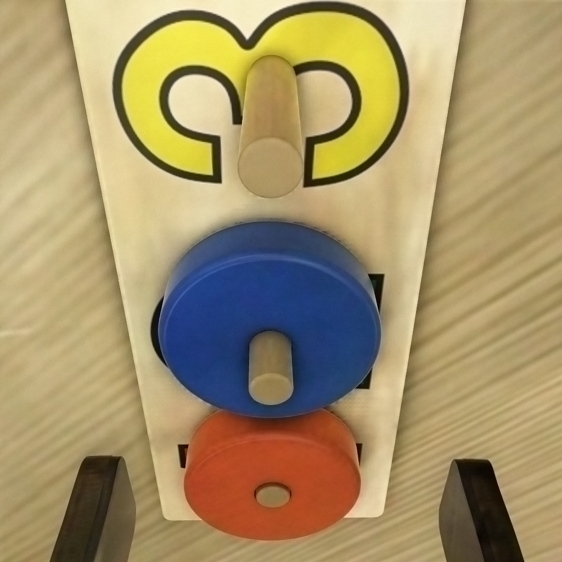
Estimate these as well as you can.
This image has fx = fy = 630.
As for the blue ring at [221, 299] and the point at [179, 407], the farther away is the point at [179, 407].
As for the point at [136, 433] and the point at [222, 125], the farther away is the point at [136, 433].
As for the point at [544, 30] and the point at [240, 547], the farther away is the point at [240, 547].
